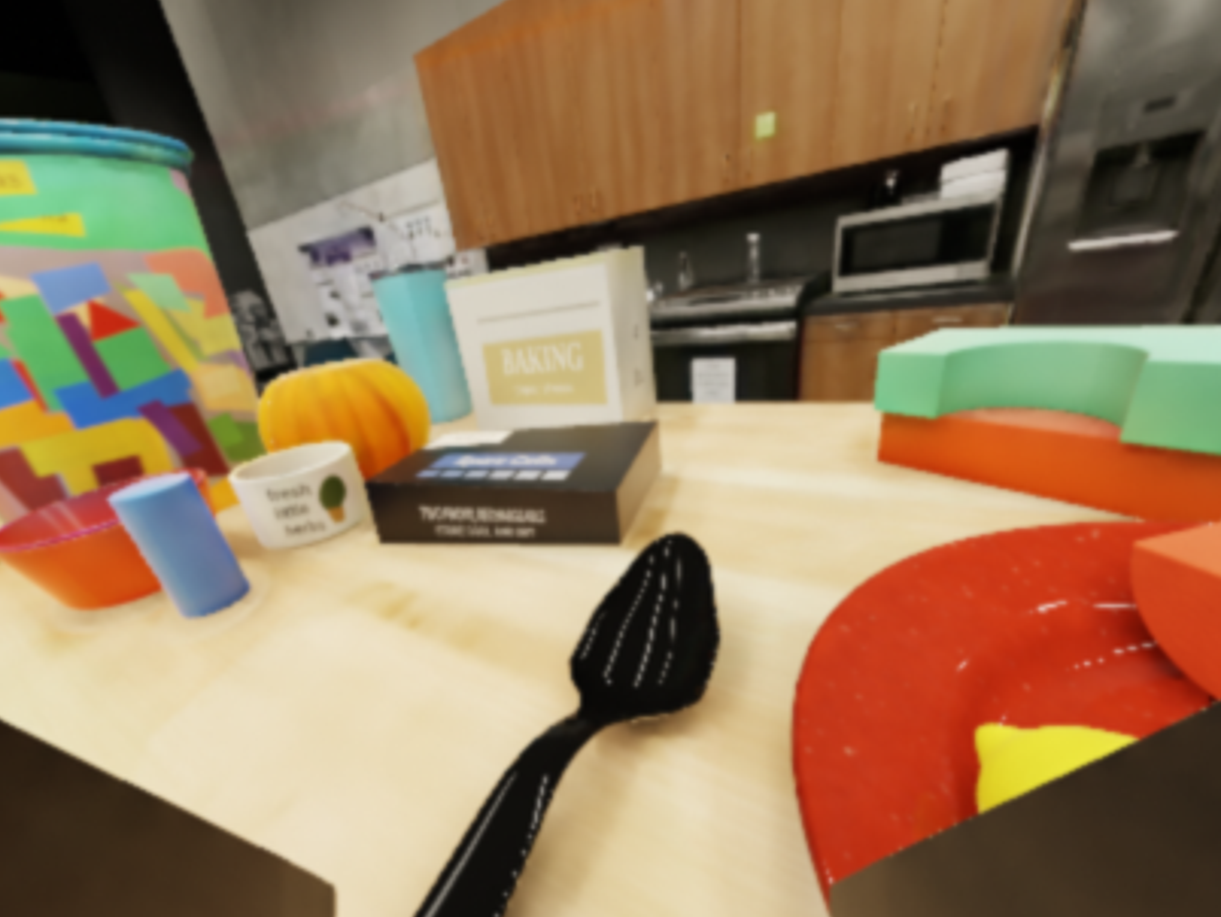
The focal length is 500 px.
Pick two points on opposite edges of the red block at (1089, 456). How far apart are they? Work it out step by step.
Physical size ≈ 4.5 cm
Edges: (1089, 506), (1090, 416)
Size in pixels = sqrt((1090 - 1089)^2 + (506 - 416)^2) = 90 px
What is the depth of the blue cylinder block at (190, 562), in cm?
27.2
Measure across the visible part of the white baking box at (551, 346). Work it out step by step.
Physical size ≈ 18.9 cm
Edges: (462, 359), (649, 332)
Size in pixels = sqrt((649 - 462)^2 + (359 - 332)^2) = 189 px
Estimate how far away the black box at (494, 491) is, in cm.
32.6
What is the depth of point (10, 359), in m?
0.37
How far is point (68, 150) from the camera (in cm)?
36.6
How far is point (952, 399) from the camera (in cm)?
28.9
